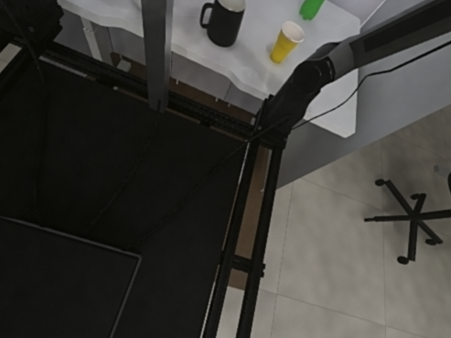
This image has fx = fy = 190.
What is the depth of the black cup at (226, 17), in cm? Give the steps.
Actual size ≈ 11.0 cm
Edge pixels: (201, 10), (241, 22)
Apparent size = √((241 - 201)² + (22 - 10)²) = 42 px
Distance from the camera = focal length × actual size / apparent size = 190 × 11.0 / 42 = 49.8 cm
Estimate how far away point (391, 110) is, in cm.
56.3
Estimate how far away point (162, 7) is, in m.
0.254
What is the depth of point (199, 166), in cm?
43.7
